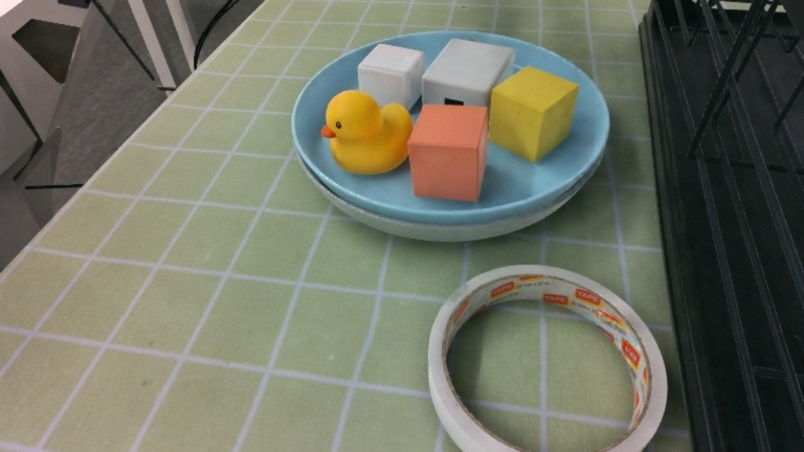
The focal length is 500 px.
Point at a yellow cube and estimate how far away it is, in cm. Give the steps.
Position in the image: (527, 114)
Opposite edges: (514, 153), (545, 72)
Span in pixels = √((545 − 514)² + (153 − 72)²) = 87 px
Actual span ≈ 4.8 cm
Depth = focal length × actual span ÷ span in pixels = 500 × 4.8 ÷ 87 = 27.6 cm
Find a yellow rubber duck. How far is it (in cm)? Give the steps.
Position in the image: (351, 123)
Opposite edges: (357, 173), (374, 100)
Span in pixels = √((374 − 357)² + (173 − 100)²) = 75 px
Actual span ≈ 4.1 cm
Depth = focal length × actual span ÷ span in pixels = 500 × 4.1 ÷ 75 = 27.3 cm
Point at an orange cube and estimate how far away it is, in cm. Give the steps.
Position in the image: (445, 153)
Opposite edges: (444, 198), (449, 104)
Span in pixels = √((449 − 444)² + (198 − 104)²) = 94 px
Actual span ≈ 4.9 cm
Depth = focal length × actual span ÷ span in pixels = 500 × 4.9 ÷ 94 = 26.1 cm
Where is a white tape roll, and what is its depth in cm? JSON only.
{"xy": [556, 286], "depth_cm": 22.7}
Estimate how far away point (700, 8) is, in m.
0.398
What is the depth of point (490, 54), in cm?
31.4
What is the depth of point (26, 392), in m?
0.218
